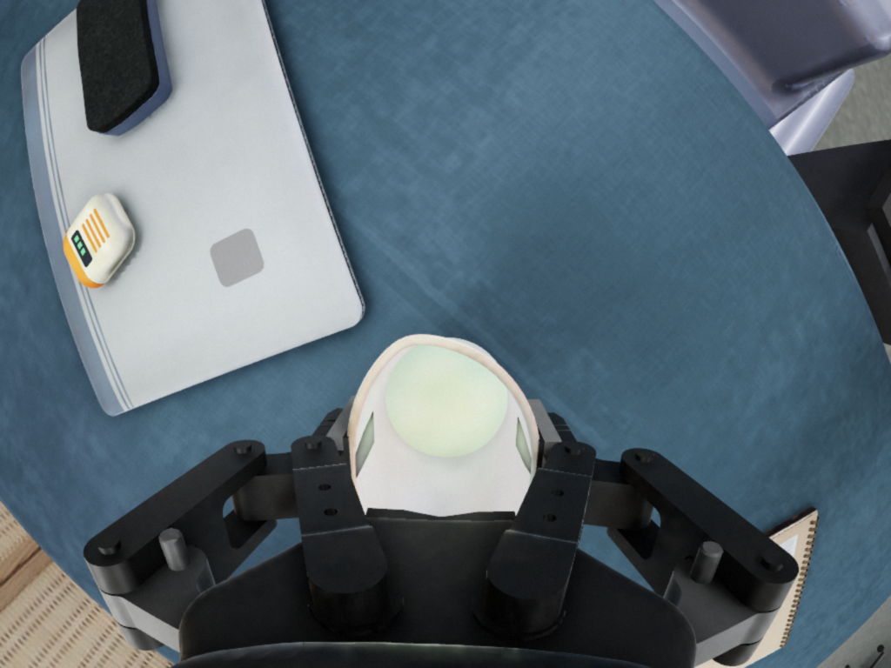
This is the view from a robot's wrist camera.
**Question:** What left/right and up/down correction puts the black whiteboard eraser dead ahead of the jaws?
A) left: 192 mm; up: 194 mm
B) right: 192 mm; up: 194 mm
C) right: 192 mm; down: 194 mm
D) left: 192 mm; down: 194 mm
**Answer:** A

**Question:** How far ahead of your fingertips is the black whiteboard eraser, counting only the way the gripper faces?
A) 60 mm
B) 29 mm
C) 85 mm
D) 42 mm
**Answer:** A

